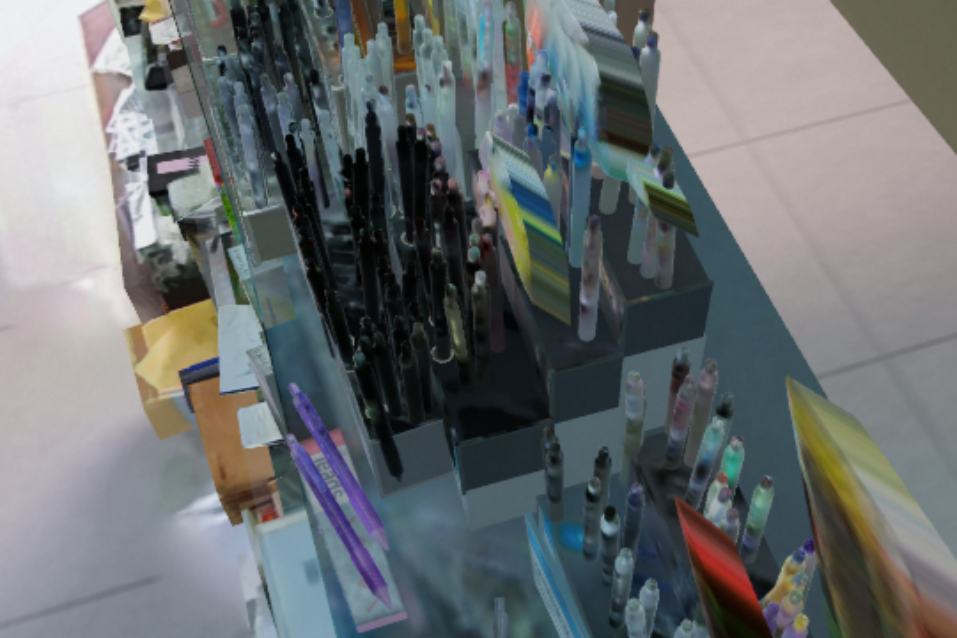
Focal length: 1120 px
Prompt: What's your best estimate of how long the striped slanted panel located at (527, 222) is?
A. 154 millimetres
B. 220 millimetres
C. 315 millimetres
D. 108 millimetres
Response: D.

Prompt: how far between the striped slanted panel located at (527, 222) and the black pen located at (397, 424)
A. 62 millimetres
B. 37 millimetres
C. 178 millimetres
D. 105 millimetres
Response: C.

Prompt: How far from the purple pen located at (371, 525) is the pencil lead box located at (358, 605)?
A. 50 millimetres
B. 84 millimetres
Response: A.

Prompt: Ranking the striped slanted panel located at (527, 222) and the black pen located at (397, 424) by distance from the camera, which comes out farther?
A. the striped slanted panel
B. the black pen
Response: B.

